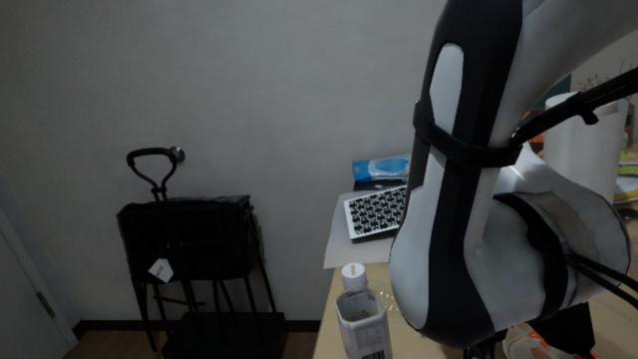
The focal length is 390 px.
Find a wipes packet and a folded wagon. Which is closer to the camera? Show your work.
Wipes packet: at (374, 170), depth ≈ 119.7 cm
Folded wagon: at (227, 237), depth ≈ 131.9 cm
Compare the depths: 119.7 < 131.9
Closer: wipes packet
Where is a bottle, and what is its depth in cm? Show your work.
Location: (356, 329)
Endpoints: (340, 328), (387, 318)
Size in pixels = √((387 − 340)² + (328 − 318)²) = 48 px
Real size ≈ 6.2 cm
Distance = focal length × real size ÷ size in pixels = 390 × 6.2 ÷ 48 = 50.4 cm
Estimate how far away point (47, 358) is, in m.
1.774
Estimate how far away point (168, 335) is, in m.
1.580
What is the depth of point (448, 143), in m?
0.221
